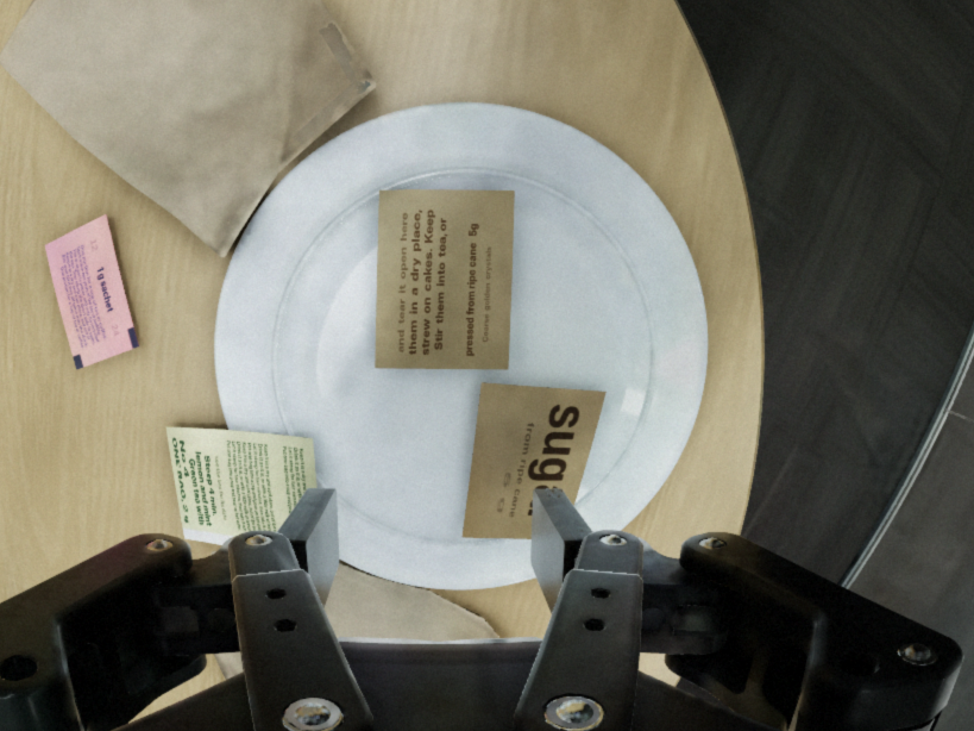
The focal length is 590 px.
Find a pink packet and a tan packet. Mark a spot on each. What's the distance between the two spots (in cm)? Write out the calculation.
Pink packet: pixel (88, 313), depth ~ 20.6 cm
Tan packet: pixel (459, 287), depth ~ 19.4 cm
Difference in the image plane ~ 14.6 cm
Depth difference = 20.6 - 19.4 = 1.2 cm
Distance = sqrt(difference in the image plane**2 + depth difference**2) = sqrt(14.6**2 + 1.2**2) = 14.6 cm
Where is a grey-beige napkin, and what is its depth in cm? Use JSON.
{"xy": [207, 72], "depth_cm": 18.9}
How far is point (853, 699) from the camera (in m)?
0.047
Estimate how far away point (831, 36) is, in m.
0.843
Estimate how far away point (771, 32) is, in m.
0.848
